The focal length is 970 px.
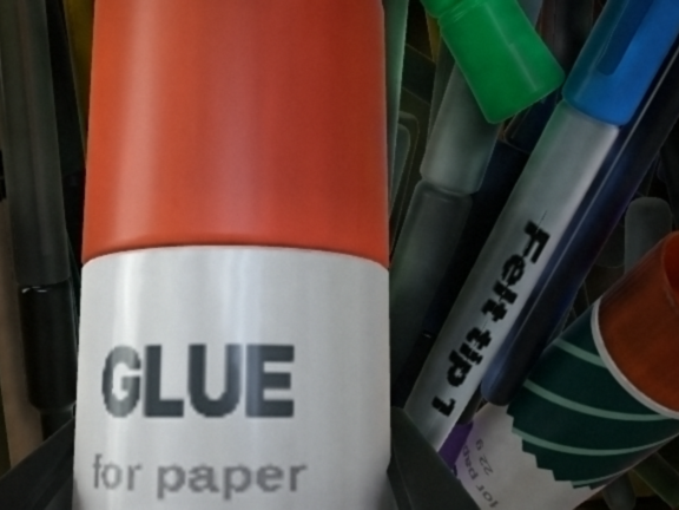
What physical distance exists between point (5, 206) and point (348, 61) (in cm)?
10.6

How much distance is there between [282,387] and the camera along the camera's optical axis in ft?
0.23

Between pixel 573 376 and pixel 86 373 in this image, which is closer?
pixel 86 373

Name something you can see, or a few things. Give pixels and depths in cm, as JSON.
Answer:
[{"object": "felt tip marker", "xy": [578, 137], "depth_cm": 15.4}, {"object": "green marker", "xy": [507, 84], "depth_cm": 15.1}]

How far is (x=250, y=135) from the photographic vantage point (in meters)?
0.07

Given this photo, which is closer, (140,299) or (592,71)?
(140,299)

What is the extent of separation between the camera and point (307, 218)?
74 mm

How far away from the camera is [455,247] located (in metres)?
0.18

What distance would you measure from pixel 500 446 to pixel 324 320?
0.12 metres

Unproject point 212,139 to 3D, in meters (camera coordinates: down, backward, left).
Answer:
(-0.009, -0.073, 0.010)

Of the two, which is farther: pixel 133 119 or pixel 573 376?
pixel 573 376

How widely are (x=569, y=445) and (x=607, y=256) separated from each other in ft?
0.18

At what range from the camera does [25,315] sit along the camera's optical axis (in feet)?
0.51

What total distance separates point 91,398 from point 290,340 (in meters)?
0.02

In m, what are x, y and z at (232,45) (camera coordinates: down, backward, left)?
(-0.016, -0.074, 0.008)

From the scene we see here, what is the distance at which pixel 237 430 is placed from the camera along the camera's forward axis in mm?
69

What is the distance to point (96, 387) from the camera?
7.4cm

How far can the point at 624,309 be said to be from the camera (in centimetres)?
15.9
